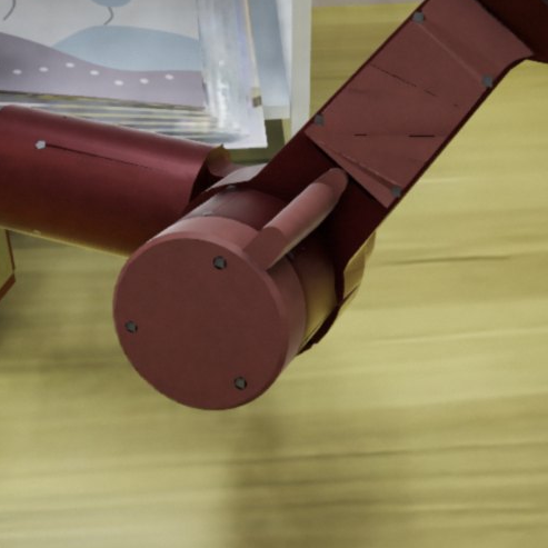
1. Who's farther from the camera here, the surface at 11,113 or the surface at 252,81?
the surface at 252,81
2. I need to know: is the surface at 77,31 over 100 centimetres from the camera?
no
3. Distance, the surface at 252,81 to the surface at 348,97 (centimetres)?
~23.8 centimetres
